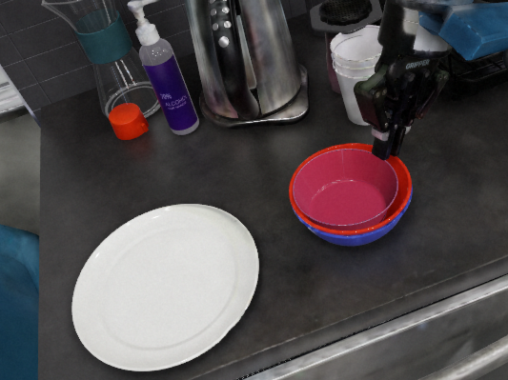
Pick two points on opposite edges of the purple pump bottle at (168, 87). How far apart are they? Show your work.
Physical size ≈ 4.5 cm
Edge pixels: (155, 93), (184, 82)
Apparent size = √((184 − 155)² + (93 − 82)²) = 31 px
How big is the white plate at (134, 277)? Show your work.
Physical size ≈ 22.5 cm
Edge pixels: (76, 332), (254, 243)
Apparent size = √((254 − 76)² + (332 − 243)²) = 199 px
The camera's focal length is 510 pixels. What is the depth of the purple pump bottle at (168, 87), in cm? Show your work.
Depth = focal length × physical size / apparent size = 510 × 4.5 / 31 = 74.0 cm
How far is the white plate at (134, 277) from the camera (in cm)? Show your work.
Depth = focal length × physical size / apparent size = 510 × 22.5 / 199 = 57.7 cm
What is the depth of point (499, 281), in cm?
58.0
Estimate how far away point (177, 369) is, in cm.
54.1
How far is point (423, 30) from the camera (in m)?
0.48
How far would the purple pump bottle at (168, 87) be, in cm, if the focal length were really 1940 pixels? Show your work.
Depth = focal length × physical size / apparent size = 1940 × 4.5 / 31 = 281.6 cm
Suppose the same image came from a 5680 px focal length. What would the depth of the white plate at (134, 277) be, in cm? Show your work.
Depth = focal length × physical size / apparent size = 5680 × 22.5 / 199 = 642.2 cm
